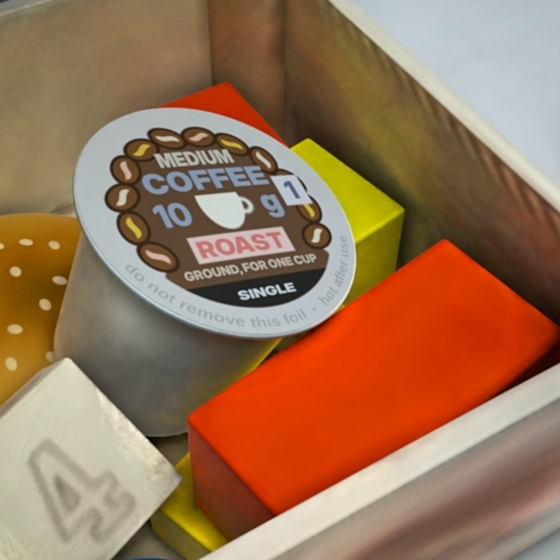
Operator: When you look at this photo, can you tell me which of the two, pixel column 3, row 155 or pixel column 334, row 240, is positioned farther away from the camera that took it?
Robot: Pixel column 3, row 155
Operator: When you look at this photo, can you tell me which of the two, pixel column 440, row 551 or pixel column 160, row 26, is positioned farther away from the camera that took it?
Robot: Pixel column 160, row 26
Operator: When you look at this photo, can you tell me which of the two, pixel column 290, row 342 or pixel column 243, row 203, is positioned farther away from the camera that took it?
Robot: Pixel column 290, row 342
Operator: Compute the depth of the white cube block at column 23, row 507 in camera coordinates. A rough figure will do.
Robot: Roughly 0.14 meters
